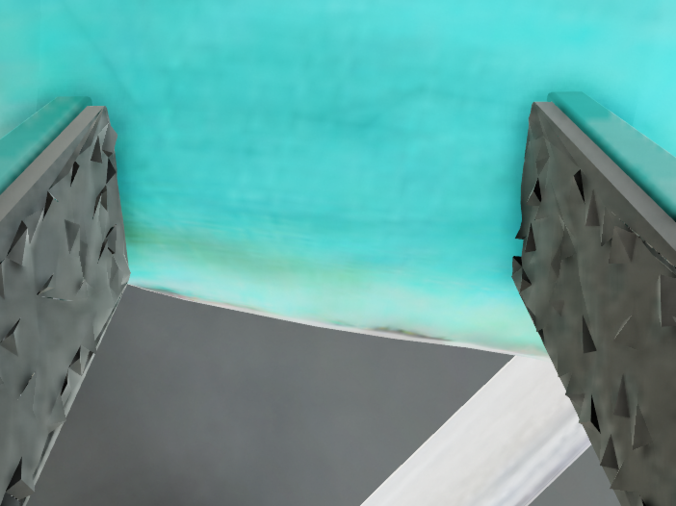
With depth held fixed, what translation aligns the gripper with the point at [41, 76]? 0.03 m left, then 0.01 m up
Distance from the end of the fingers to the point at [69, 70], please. About 0.03 m
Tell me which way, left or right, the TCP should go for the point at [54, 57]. Left
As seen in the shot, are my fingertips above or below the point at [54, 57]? Below
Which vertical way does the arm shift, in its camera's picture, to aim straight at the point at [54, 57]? Up
